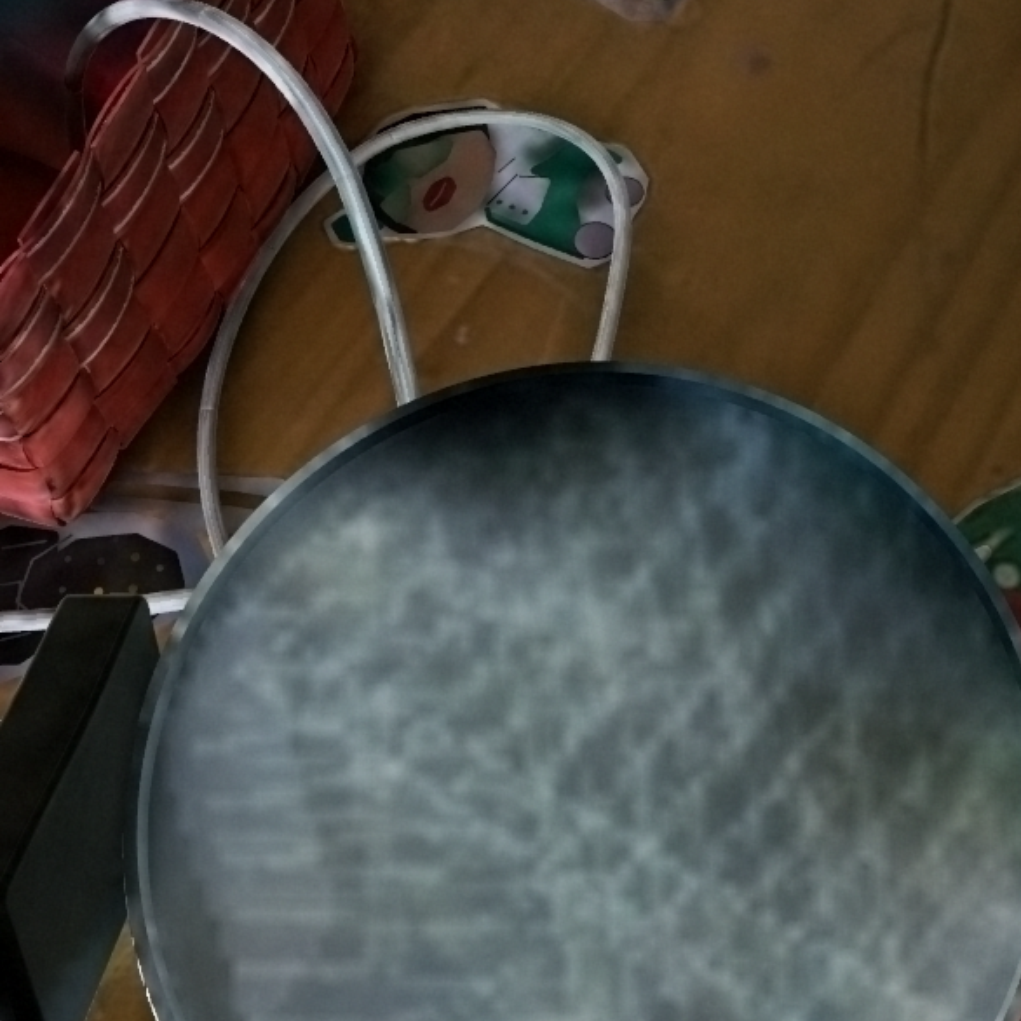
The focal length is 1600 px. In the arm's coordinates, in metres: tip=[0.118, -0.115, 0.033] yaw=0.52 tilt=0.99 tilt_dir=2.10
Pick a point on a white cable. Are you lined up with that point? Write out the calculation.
White cable: pixel (396, 331)
Going straight down, the gripper lands at: (643, 846)
Offset right in the image ≈ -0.033 m
Offset up in the image ≈ 0.051 m
Image right, in the arm's axes = (cos(yaw), sin(yaw)) = (cos(0.52), sin(0.52)) = (0.868, 0.497)
Image up, in the arm's axes = (-sin(yaw), cos(yaw)) = (-0.497, 0.868)
Move = offset right × image right + offset up × image up = -0.033 × (0.868, 0.497) + 0.051 × (-0.497, 0.868) = (-0.054, 0.028) m
Target = tip + move = (0.118, -0.115) + (-0.054, 0.028) = (0.064, -0.087) m
Distance to move = √((-0.054)² + 0.028²) = 0.061 m
Lined up (within 0.02 m)? 0.061 ≥ 0.02, so no
